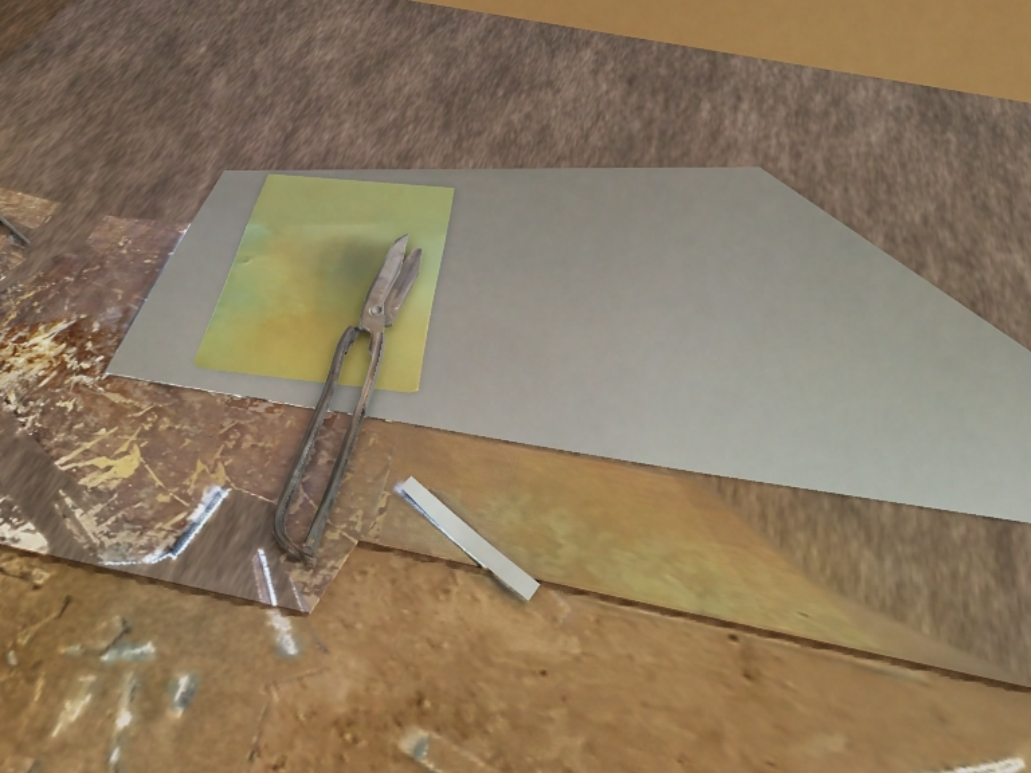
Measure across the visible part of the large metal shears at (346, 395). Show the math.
Physical size: about 5.8 cm
Opposite edges: (323, 387), (369, 403)
Size in the image = sqrt((369 - 323)^2 + (403 - 387)^2) = 49 px
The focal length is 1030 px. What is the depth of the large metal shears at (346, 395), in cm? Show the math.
Depth = focal length * physical size / size in the image = 1030 * 5.8 / 49 = 121.9 cm
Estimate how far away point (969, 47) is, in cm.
186.3
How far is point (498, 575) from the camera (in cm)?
106.4
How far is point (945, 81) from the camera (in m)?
1.783
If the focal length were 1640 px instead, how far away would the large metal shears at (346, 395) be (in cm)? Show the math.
Depth = focal length * physical size / size in the image = 1640 * 5.8 / 49 = 194.1 cm
